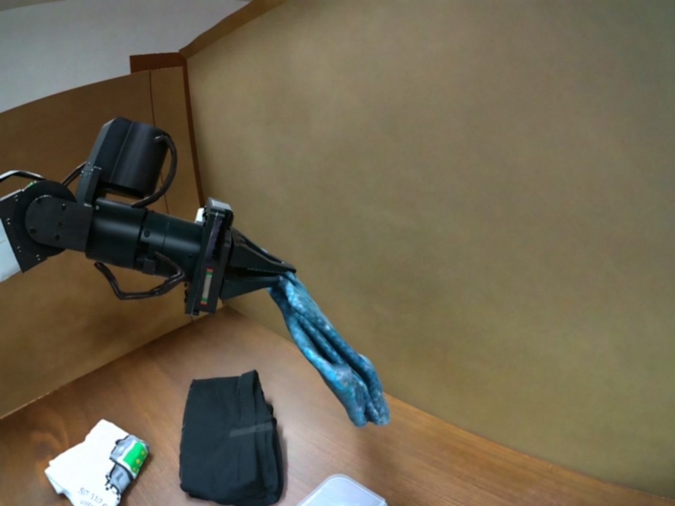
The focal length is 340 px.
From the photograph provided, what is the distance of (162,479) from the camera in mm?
428

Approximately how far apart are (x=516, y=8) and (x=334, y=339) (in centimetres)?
38.7

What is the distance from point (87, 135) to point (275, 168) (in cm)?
44.8

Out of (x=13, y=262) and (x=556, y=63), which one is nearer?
(x=13, y=262)

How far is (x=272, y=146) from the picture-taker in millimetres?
603

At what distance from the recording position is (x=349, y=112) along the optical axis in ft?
1.522

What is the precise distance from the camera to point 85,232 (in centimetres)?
21.1

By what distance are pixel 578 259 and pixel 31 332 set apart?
3.307ft

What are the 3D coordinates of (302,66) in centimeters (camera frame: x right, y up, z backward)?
(-5.6, 29.9, -49.0)

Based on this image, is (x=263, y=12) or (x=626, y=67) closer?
(x=626, y=67)

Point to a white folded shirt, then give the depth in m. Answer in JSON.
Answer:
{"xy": [76, 470], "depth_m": 0.375}

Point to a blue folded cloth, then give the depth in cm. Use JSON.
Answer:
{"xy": [329, 353], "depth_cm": 28.8}

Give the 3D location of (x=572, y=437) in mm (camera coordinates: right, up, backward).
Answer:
(344, -271, -365)

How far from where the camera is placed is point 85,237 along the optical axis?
0.212 m

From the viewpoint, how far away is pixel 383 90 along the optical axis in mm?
414

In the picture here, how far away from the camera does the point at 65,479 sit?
35.7 centimetres

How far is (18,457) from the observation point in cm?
38.8

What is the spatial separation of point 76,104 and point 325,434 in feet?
2.752

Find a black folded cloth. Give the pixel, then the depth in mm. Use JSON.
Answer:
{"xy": [240, 458], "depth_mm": 439}

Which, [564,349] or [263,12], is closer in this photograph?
[564,349]
